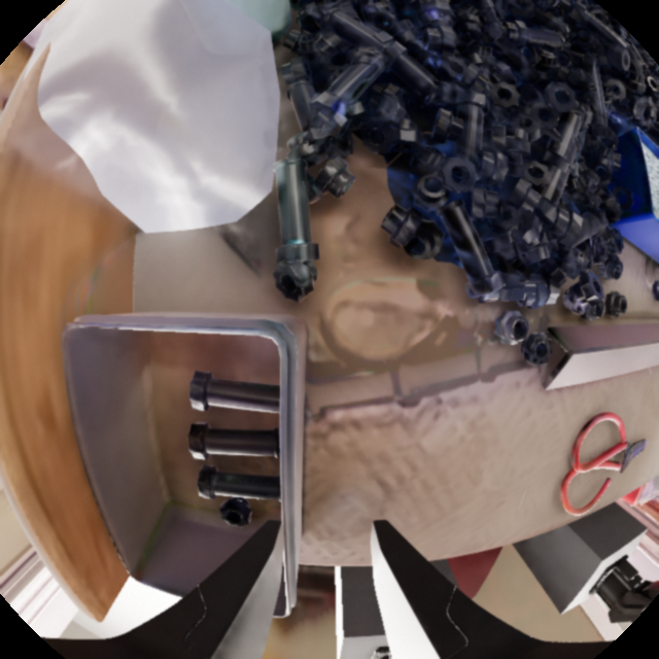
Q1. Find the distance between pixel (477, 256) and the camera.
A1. 12.0cm

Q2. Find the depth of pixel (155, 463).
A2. 14.0cm

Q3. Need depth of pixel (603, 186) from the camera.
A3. 11.6cm

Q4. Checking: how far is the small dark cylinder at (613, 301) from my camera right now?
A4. 13.1cm

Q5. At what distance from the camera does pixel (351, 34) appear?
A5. 9.2cm

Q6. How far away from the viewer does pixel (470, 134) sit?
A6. 10.5cm

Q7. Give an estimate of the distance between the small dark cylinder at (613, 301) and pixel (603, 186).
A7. 7.9cm

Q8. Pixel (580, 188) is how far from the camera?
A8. 11.3cm

